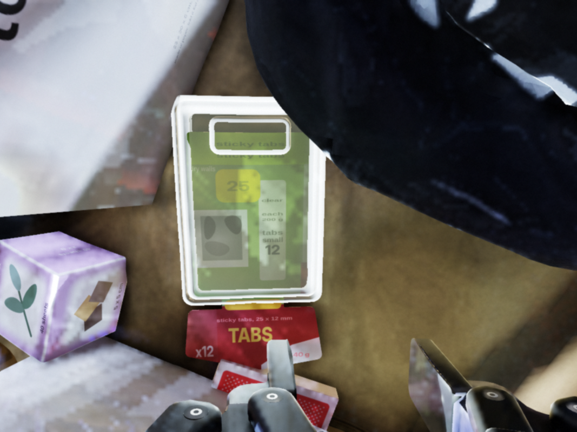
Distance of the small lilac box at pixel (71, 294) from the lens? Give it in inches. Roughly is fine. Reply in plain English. The small lilac box at pixel (71, 294) sits 11 in from the camera.
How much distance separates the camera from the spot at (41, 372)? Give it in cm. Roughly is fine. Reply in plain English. The camera is separated from the spot at (41, 372) by 27 cm.
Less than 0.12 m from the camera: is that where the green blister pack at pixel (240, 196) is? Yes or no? no
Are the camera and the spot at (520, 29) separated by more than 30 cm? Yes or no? no
